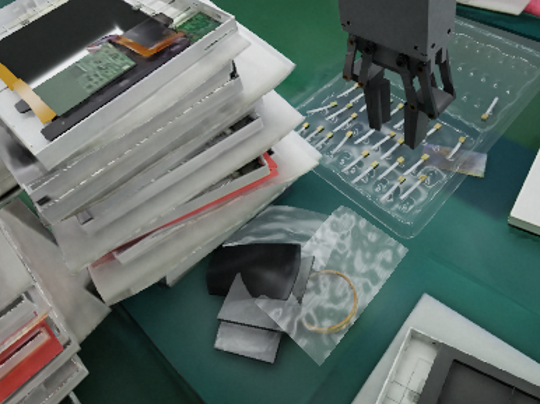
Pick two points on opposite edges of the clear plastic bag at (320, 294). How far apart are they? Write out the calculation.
Real span ≈ 19.9 cm
Edge pixels: (287, 334), (379, 228)
Span in pixels = √((379 − 287)² + (334 − 228)²) = 140 px
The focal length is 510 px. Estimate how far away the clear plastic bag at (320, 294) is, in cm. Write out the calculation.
Distance from the camera = focal length × real span ÷ span in pixels = 510 × 19.9 ÷ 140 = 72.5 cm
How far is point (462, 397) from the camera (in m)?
0.555
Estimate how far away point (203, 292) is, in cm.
72.4
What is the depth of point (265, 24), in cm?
116.8
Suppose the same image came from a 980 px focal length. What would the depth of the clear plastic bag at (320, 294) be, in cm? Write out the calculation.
Distance from the camera = focal length × real span ÷ span in pixels = 980 × 19.9 ÷ 140 = 139.3 cm
